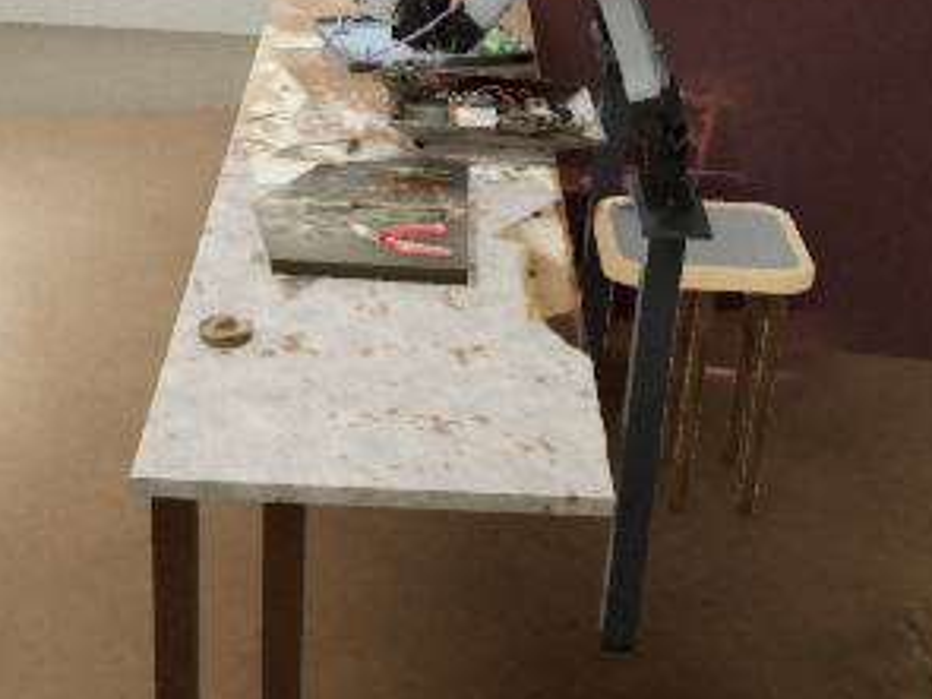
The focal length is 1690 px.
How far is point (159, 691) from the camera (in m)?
1.923
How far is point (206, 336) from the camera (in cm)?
204.8
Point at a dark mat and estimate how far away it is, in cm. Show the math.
Location: (317, 238)
Edges: (253, 209), (466, 222)
Size in pixels = √((466 − 253)² + (222 − 209)²) = 213 px
True size ≈ 30.2 cm
Distance from the camera = focal length × true size / size in pixels = 1690 × 30.2 / 213 = 239.6 cm
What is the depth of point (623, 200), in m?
3.259
